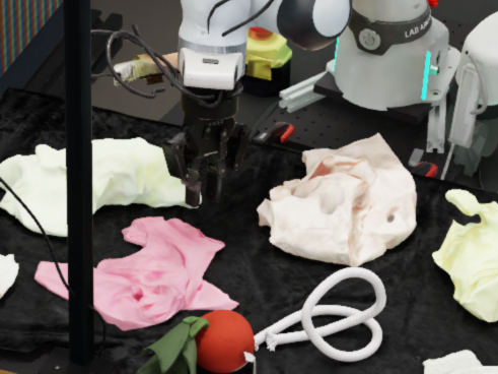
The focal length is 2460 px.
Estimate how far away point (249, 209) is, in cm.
330.4
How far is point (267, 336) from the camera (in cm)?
304.3
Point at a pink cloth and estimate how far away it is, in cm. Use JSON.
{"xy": [161, 265], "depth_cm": 316.4}
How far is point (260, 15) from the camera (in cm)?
315.2
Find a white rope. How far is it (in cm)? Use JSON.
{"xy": [374, 343], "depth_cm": 305.0}
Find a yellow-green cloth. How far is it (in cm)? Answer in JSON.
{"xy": [491, 264], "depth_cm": 313.0}
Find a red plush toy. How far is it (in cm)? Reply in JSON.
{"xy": [221, 353], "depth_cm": 295.7}
